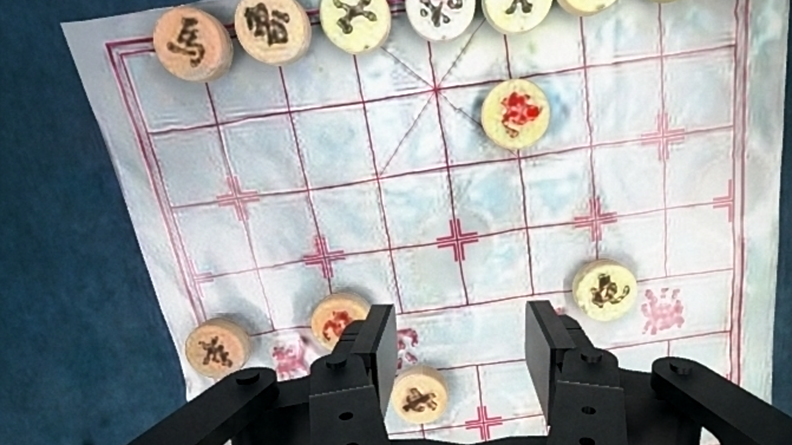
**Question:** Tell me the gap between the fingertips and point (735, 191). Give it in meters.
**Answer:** Around 0.134 m to point (735, 191).

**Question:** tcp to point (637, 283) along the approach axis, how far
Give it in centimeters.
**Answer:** 6.1 cm or so.

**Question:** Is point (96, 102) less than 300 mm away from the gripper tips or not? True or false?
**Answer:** True.

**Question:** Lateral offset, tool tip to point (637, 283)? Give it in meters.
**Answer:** Roughly 0.078 m to the right for point (637, 283).

